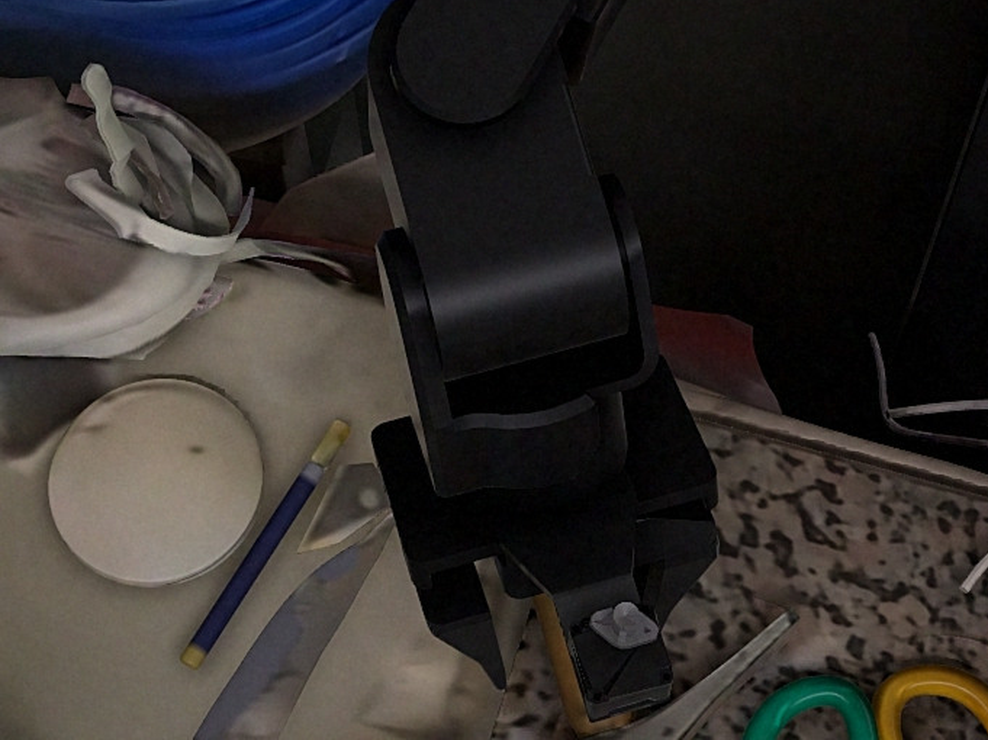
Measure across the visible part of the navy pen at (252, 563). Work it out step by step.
Real size ≈ 10.6 cm
Edges: (187, 665), (344, 423)
Size in pixels = sqrt((344 - 187)^2 + (665 - 423)^2) = 288 px
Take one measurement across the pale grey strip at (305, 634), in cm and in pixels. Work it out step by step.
Real size ≈ 2.3 cm
Edges: (274, 615), (326, 646)
Size in pixels = sqrt((326 - 274)^2 + (646 - 615)^2) = 61 px
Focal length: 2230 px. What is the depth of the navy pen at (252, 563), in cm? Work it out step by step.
Distance = focal length * real size / size in pixels = 2230 * 10.6 / 288 = 82.1 cm
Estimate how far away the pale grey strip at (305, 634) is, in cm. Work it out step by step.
Distance = focal length * real size / size in pixels = 2230 * 2.3 / 61 = 84.1 cm
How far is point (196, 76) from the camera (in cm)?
100.7
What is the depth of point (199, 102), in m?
1.034
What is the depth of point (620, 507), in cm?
69.7
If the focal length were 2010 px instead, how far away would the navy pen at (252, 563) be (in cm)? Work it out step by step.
Distance = focal length * real size / size in pixels = 2010 * 10.6 / 288 = 74.0 cm
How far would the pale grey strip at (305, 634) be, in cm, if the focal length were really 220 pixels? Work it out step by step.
Distance = focal length * real size / size in pixels = 220 * 2.3 / 61 = 8.3 cm
